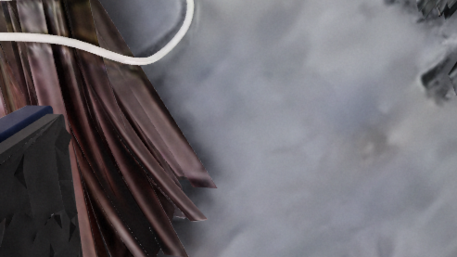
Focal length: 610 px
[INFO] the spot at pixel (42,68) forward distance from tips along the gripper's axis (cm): 9.4
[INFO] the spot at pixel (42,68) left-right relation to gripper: left
